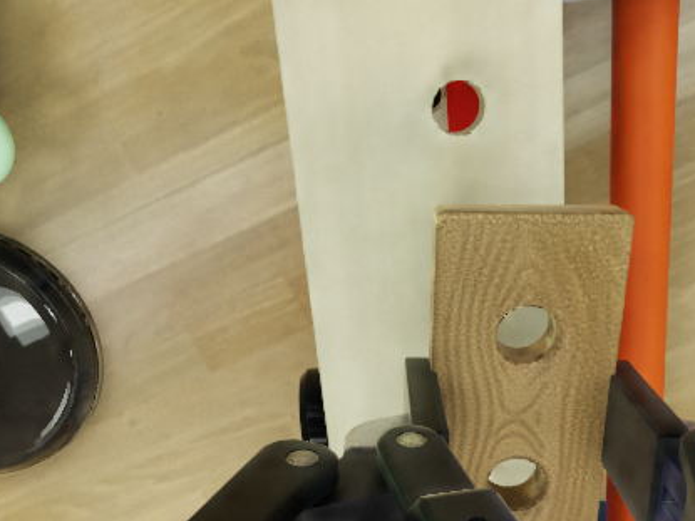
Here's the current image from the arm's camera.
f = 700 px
The z-distance from the camera to the black pot lid located at (x=14, y=342) is 0.314 metres.
The nearer to the camera, of the point at (x=645, y=322) and the point at (x=141, y=131), is the point at (x=645, y=322).
From the viewpoint of this photo, the point at (x=169, y=159) is 0.308 metres away.
The depth of the point at (x=650, y=315) is 0.245 metres.
The distance from the camera to the point at (x=201, y=510) is 0.098 metres.
The 3D distance between the point at (x=645, y=322) and the black pot lid located at (x=14, y=342) comes to 0.263 metres.
The estimated depth of the point at (x=17, y=176) from the camera is 0.312 metres.
The camera sees the point at (x=327, y=74) at a depth of 0.179 metres.
